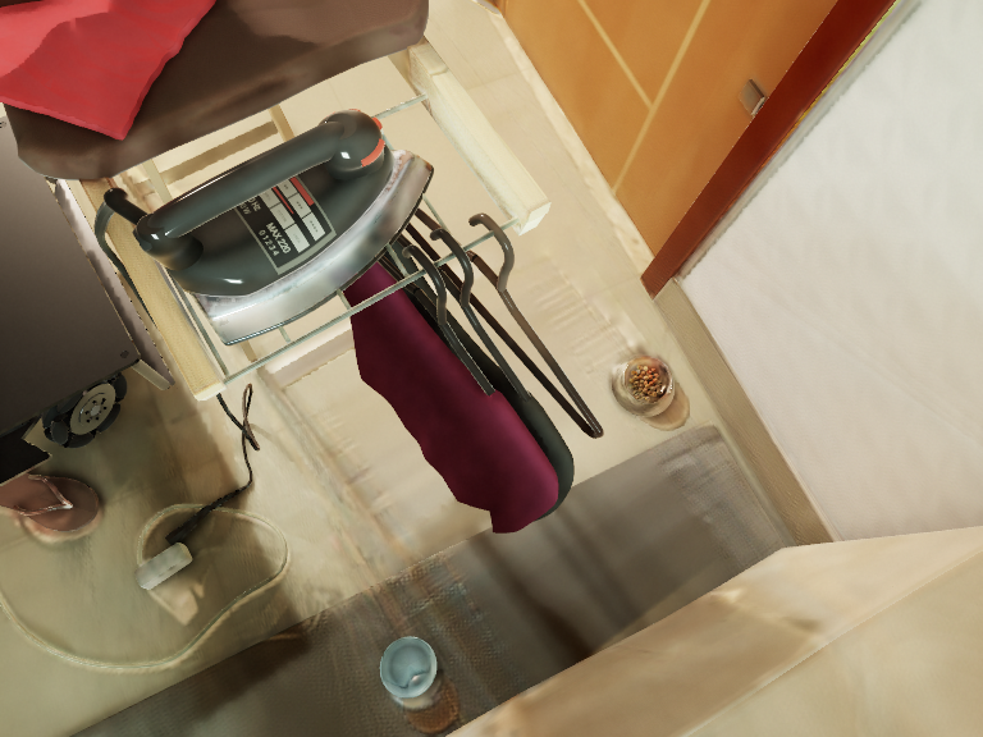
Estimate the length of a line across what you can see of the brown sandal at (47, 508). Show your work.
Physical size ~ 9.6 cm
Edges: (44, 527), (52, 477)
Apparent size = sqrt((52 - 44)**2 + (527 - 477)**2) = 51 px
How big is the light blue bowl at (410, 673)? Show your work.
Physical size ~ 10.4 cm
Edges: (380, 667), (436, 667)
Apparent size = 436 - 380 = 56 px
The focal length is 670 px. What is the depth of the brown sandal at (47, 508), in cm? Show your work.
Distance = focal length * physical size / apparent size = 670 * 9.6 / 51 = 126.1 cm
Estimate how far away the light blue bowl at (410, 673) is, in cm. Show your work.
Distance = focal length * physical size / apparent size = 670 * 10.4 / 56 = 124.4 cm
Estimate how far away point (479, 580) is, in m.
1.35
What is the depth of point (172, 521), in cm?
133.9
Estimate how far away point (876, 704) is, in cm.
74.2
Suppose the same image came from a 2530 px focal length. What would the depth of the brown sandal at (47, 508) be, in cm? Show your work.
Distance = focal length * physical size / apparent size = 2530 * 9.6 / 51 = 476.2 cm
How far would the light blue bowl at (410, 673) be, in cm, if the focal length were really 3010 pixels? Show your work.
Distance = focal length * physical size / apparent size = 3010 * 10.4 / 56 = 559.0 cm
